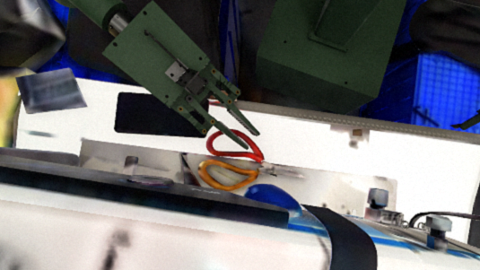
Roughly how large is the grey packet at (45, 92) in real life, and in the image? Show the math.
True size ≈ 10.3 cm
Edges: (21, 97), (78, 87)
Size in pixels = sqrt((78 - 21)^2 + (97 - 87)^2) = 58 px
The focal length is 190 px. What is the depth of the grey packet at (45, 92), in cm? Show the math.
Depth = focal length * true size / size in pixels = 190 * 10.3 / 58 = 33.7 cm
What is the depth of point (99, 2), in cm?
21.3
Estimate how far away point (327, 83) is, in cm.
80.0
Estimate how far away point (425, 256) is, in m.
0.135
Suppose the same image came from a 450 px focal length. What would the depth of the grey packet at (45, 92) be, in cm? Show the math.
Depth = focal length * true size / size in pixels = 450 * 10.3 / 58 = 79.9 cm
